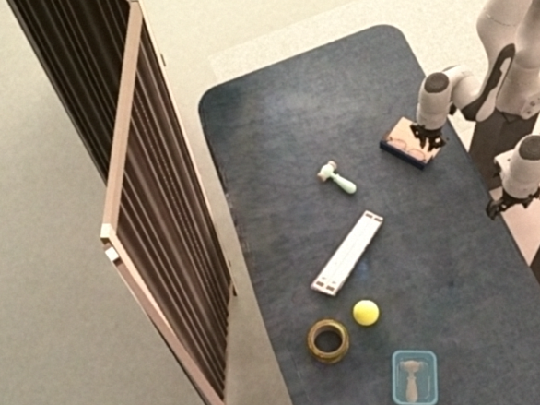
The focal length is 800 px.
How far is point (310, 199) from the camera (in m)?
2.634
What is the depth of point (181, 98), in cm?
379.5
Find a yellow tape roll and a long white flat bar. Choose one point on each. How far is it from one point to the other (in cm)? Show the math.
Yellow tape roll: at (320, 356), depth ≈ 236.4 cm
Long white flat bar: at (341, 259), depth ≈ 251.3 cm
Gap in the image plane ≈ 30.1 cm
Depth gap = 251.3 − 236.4 = 14.9 cm
Straight-line distance = √(gap in the image plane² + depth gap²) = √(30.1² + 14.9²) = 33.6 cm
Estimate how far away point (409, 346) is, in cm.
239.7
